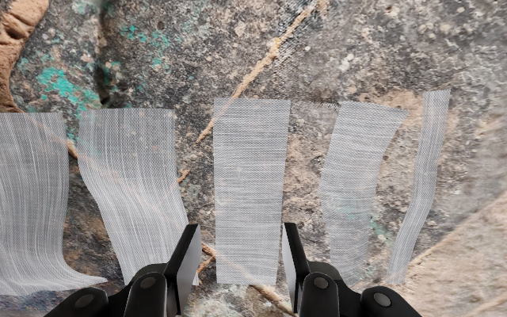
fingertip offset to the narrow gray mesh strip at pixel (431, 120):
right 24 cm; up 5 cm; forward 18 cm
the gray mesh offcut at pixel (349, 169) left-right offset relative to the gripper:
right 14 cm
approach-axis distance from fingertips to the gray mesh band at pixel (258, 182):
17 cm
the gray mesh offcut at pixel (349, 169) offset from the jaw tips along pointing direction:
17 cm
